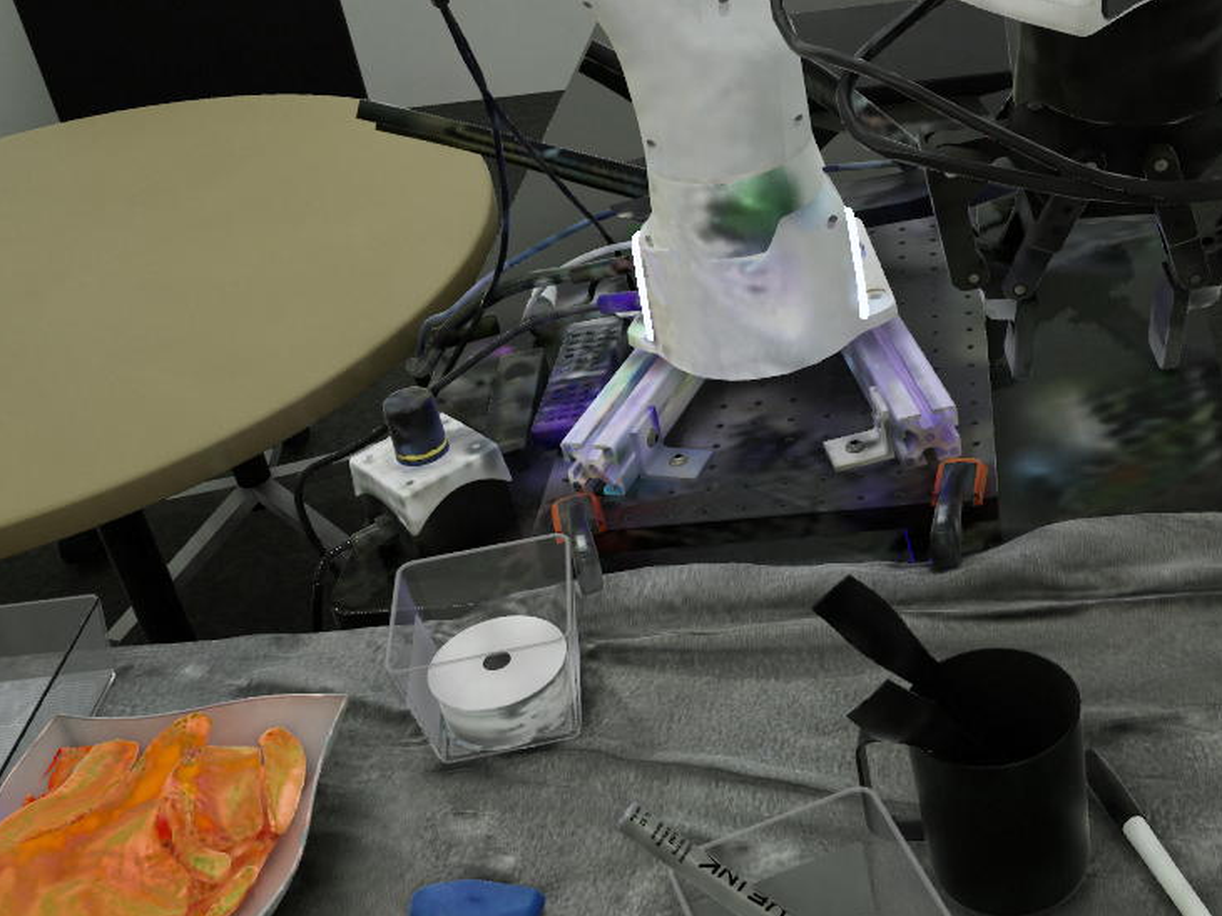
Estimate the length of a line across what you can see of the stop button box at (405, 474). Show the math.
Physical size ≈ 10.4 cm
Edge pixels: (352, 483), (503, 459)
Size in pixels = √((503 - 352)² + (483 - 459)²) = 153 px
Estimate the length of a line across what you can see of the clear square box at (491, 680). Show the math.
Physical size ≈ 12.0 cm
Edge pixels: (467, 550), (505, 752)
Size in pixels = √((505 - 467)² + (752 - 550)²) = 206 px
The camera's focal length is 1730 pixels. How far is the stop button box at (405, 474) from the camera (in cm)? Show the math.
Depth = focal length × physical size / size in pixels = 1730 × 10.4 / 153 = 117.6 cm
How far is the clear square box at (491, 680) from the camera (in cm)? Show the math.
Depth = focal length × physical size / size in pixels = 1730 × 12.0 / 206 = 100.8 cm
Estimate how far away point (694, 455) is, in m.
1.181
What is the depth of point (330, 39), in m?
2.335
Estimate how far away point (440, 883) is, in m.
0.879
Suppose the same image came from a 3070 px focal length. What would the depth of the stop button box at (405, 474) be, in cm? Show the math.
Depth = focal length × physical size / size in pixels = 3070 × 10.4 / 153 = 208.7 cm
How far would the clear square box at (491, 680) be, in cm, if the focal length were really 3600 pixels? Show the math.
Depth = focal length × physical size / size in pixels = 3600 × 12.0 / 206 = 209.7 cm
